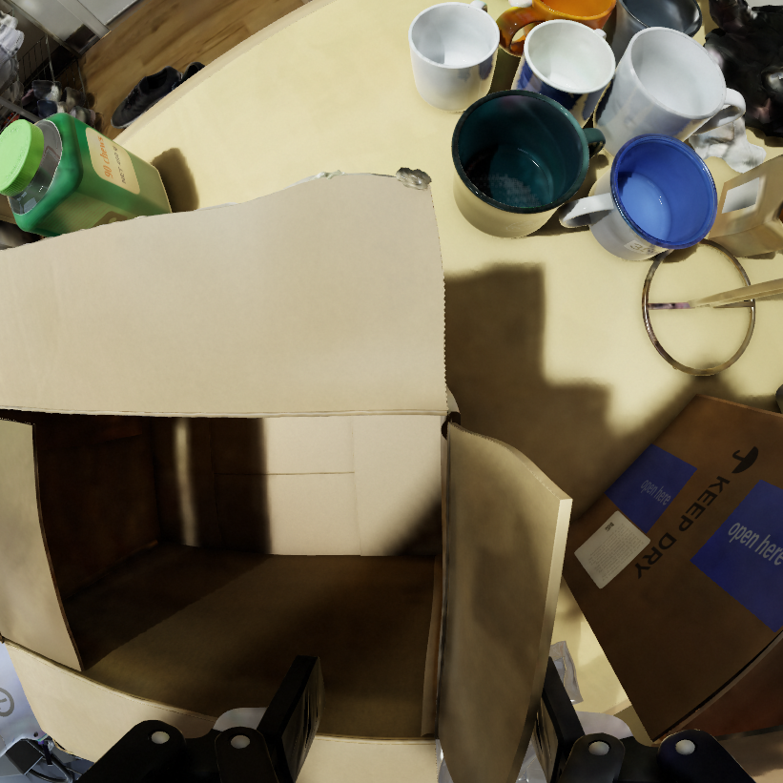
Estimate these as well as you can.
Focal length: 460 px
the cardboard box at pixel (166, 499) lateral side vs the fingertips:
left
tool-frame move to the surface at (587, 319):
14.0 cm right; 13.5 cm up; 28.5 cm forward
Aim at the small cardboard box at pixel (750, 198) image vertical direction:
up
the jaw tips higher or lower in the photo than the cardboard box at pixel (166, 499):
lower
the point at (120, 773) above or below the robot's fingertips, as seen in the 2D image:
below
